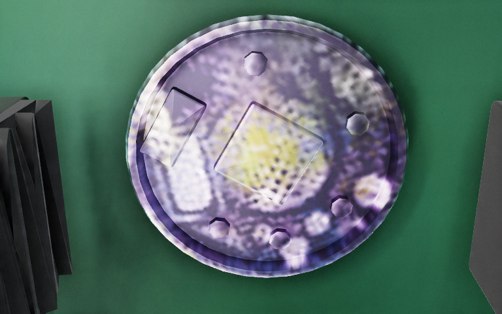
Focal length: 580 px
Is pixel column 394, row 210 sitting left or right of the fingertips? Format: JSON Answer: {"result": "right"}
Find: distance between gripper tips and pixel column 206, row 1. Use centimeters. Roughly is fine. Format: JSON Answer: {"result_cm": 3}
How far apart sideways are the gripper tips and the round purple disc seen at column 323, row 153, and in what direction? Use centimeters. Roughly is fine. Format: JSON Positive means right. Answer: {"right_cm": 1}
Before approaching pixel column 21, row 86, how far must I move horizontally and vertically to be lined up? Use centimeters. Roughly is fine. Format: JSON Positive means right and up. Answer: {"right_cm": -4, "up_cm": 1}
Estimate the distance from the camera to the round purple disc seen at column 323, row 153. Use centimeters. Roughly is fine. Format: JSON Answer: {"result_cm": 9}
Please report the up or down distance, in the wrist camera image, between the gripper's pointing line and pixel column 394, row 210. Use centimeters. Roughly is fine. Format: JSON Use signs: + is up. Answer: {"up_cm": -1}
